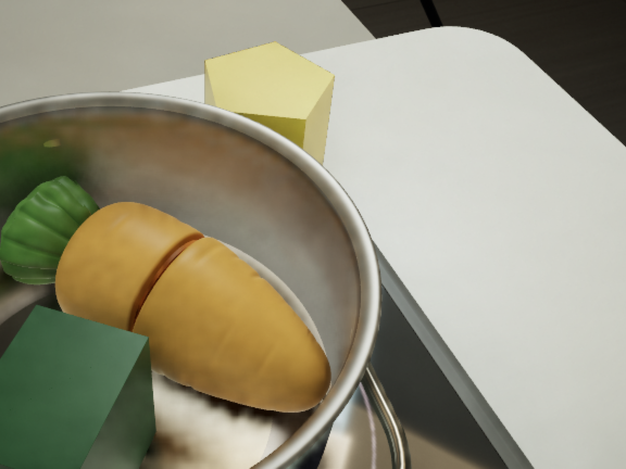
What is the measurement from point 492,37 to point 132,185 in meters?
0.190

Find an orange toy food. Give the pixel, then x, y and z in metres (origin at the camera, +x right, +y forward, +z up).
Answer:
[250, 357], at (-0.015, 0.194, -0.029)

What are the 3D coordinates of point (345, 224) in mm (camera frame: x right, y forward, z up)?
(7, 194, 2)

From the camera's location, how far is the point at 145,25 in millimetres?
565

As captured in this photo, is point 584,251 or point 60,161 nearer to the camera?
point 60,161

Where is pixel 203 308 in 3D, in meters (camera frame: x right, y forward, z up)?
(-0.025, 0.195, -0.017)

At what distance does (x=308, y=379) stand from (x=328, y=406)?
0.040m

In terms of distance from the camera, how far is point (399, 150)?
0.301 metres

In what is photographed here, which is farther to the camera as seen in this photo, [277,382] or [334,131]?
[334,131]

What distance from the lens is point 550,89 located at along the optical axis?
335 mm

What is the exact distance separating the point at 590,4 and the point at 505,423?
1425 millimetres

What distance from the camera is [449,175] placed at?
29.4 cm

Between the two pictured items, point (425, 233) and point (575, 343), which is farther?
point (425, 233)

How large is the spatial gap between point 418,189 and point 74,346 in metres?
0.146

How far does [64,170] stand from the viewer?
228 millimetres

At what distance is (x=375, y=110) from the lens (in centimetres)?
31.6

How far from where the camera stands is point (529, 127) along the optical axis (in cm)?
31.7

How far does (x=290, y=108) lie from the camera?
24.2 cm
